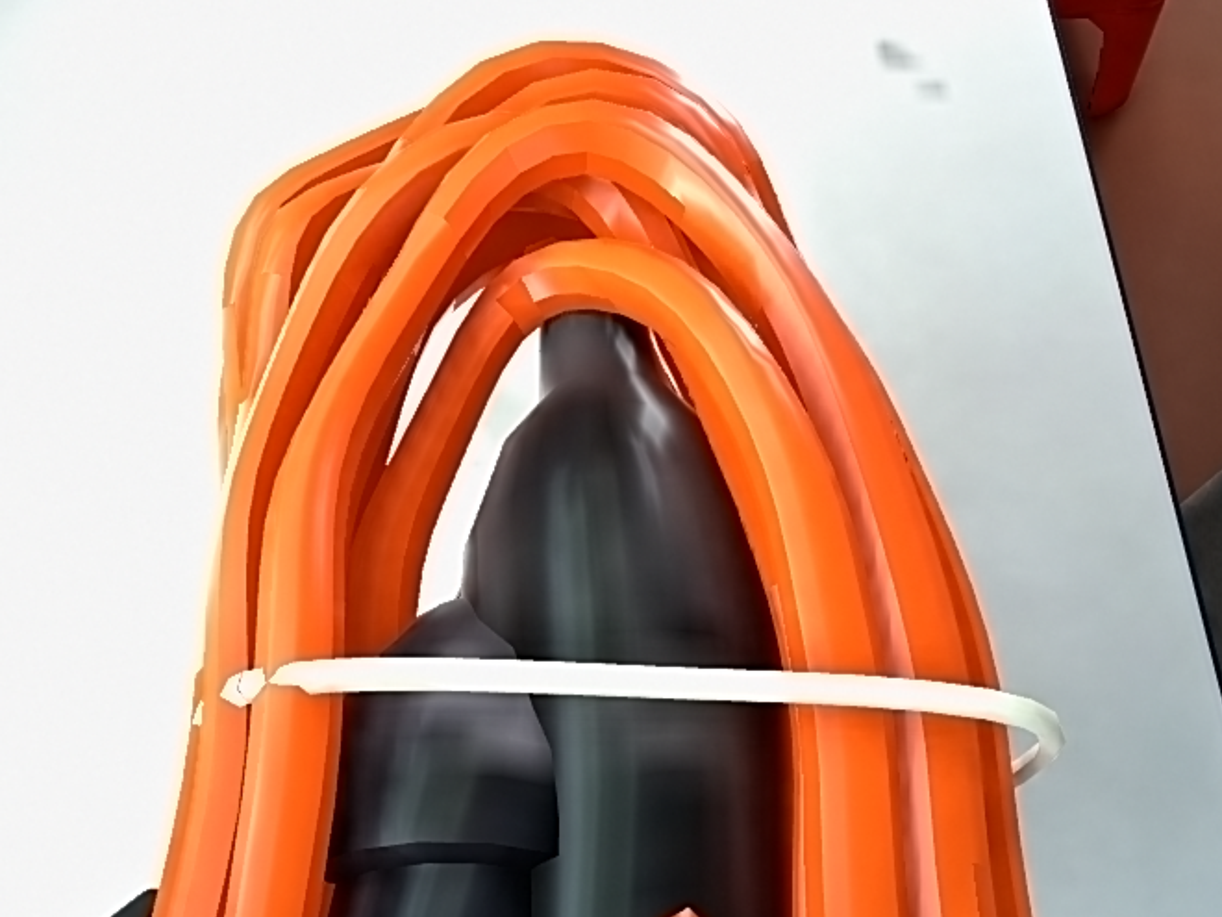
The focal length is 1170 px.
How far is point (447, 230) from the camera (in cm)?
10.4
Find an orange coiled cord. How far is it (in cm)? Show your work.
Pixel: (458, 856)
Opposite edges: (196, 648), (997, 675)
Size in pixels = sqrt((997 - 196)^2 + (675 - 648)^2) = 801 px
Actual size ≈ 6.3 cm
Distance = focal length * actual size / size in pixels = 1170 * 6.3 / 801 = 9.2 cm
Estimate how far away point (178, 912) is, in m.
0.084
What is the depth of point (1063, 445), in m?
0.214
